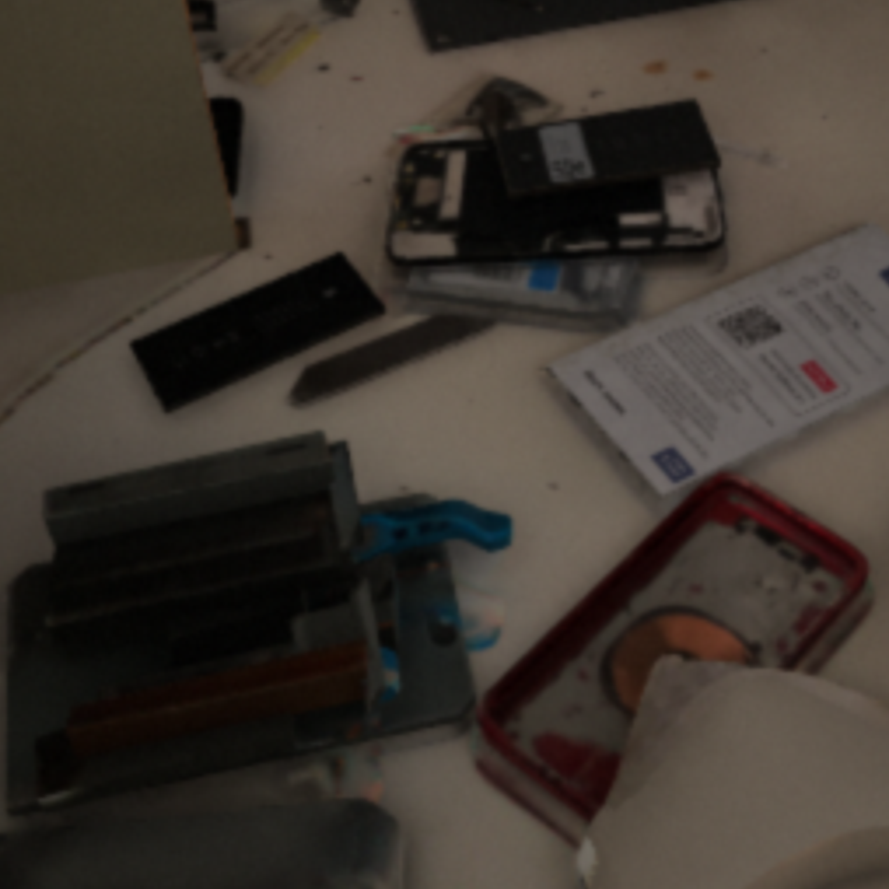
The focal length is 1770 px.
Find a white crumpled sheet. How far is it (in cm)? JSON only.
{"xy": [677, 859], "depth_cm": 54.8}
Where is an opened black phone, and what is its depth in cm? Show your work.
Pixel: (432, 215)
Edge pixels: (388, 205), (720, 189)
Span in the image = √((720 - 388)² + (205 - 189)²) = 332 px
Actual span ≈ 15.1 cm
Depth = focal length · actual span / span in the image = 1770 · 15.1 / 332 = 80.5 cm
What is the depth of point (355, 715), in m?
0.618
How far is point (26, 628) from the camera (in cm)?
64.9
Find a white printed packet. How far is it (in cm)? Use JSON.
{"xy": [855, 313], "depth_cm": 75.0}
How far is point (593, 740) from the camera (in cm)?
61.1
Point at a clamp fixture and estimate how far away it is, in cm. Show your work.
Pixel: (330, 621)
Edge pixels: (7, 659), (451, 563)
Span in the image = √((451 - 7)² + (659 - 563)²) = 454 px
Actual span ≈ 16.4 cm
Depth = focal length · actual span / span in the image = 1770 · 16.4 / 454 = 63.9 cm
